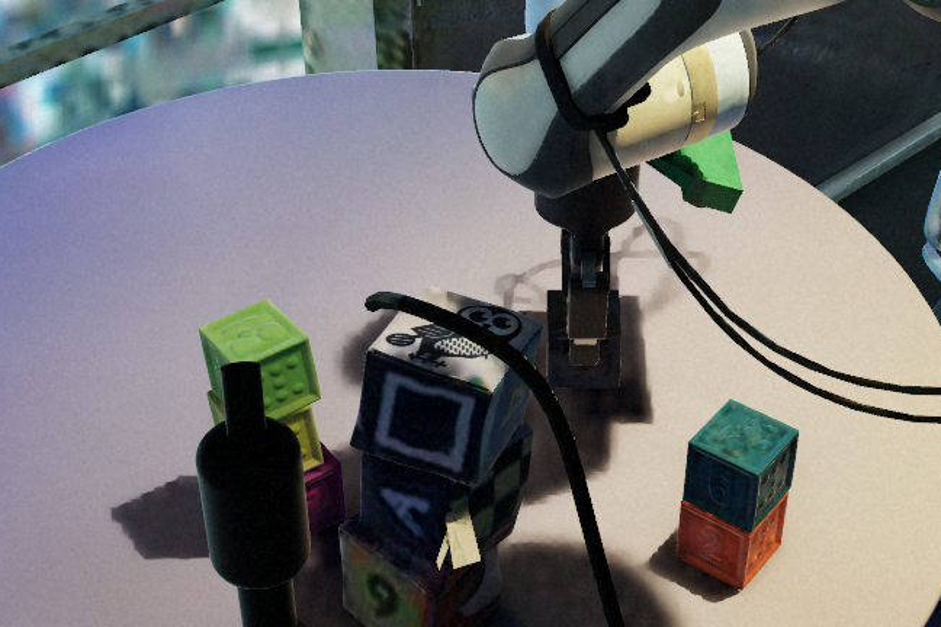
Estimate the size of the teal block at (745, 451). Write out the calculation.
True size: about 7.6 cm
Edge pixels: (715, 516), (763, 413)
Size in the image = sqrt((763 - 715)^2 + (516 - 413)^2) = 114 px
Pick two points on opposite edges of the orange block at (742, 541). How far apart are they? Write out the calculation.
True size: about 7.5 cm
Edge pixels: (677, 541), (781, 541)
Size in the image = 781 - 677 = 104 px
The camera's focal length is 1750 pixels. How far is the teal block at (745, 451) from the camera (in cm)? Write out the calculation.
Depth = focal length * true size / size in the image = 1750 * 7.6 / 114 = 116.7 cm
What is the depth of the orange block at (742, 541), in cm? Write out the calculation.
Depth = focal length * true size / size in the image = 1750 * 7.5 / 104 = 126.2 cm
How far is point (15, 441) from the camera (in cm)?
130.0
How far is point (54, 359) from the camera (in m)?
1.373
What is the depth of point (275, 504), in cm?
52.8
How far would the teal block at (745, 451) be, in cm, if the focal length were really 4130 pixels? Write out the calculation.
Depth = focal length * true size / size in the image = 4130 * 7.6 / 114 = 275.3 cm
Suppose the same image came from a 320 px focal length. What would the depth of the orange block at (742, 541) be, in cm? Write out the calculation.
Depth = focal length * true size / size in the image = 320 * 7.5 / 104 = 23.1 cm
